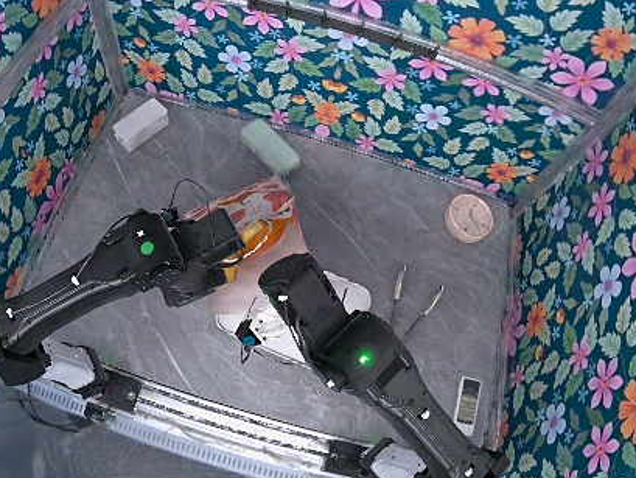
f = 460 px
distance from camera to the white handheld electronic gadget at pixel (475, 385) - 977 mm
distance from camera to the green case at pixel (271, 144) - 1122 mm
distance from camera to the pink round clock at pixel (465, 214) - 1146 mm
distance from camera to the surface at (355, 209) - 1134 mm
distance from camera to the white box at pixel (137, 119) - 1087 mm
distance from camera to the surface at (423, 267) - 1099 mm
